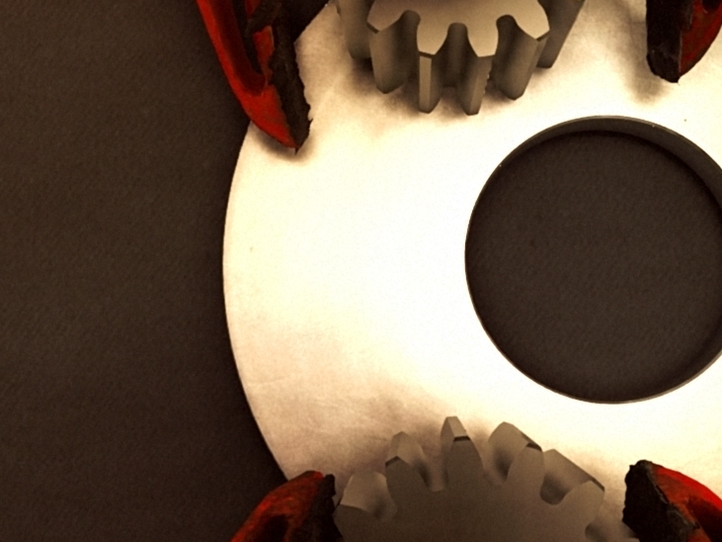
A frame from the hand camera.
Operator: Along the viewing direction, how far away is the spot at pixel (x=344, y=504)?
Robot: Roughly 3.2 inches.
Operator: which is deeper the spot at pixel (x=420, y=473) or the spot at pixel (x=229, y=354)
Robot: The spot at pixel (x=229, y=354), it's more distant.
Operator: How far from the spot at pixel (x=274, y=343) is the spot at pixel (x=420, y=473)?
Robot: My estimate is 1.9 inches.
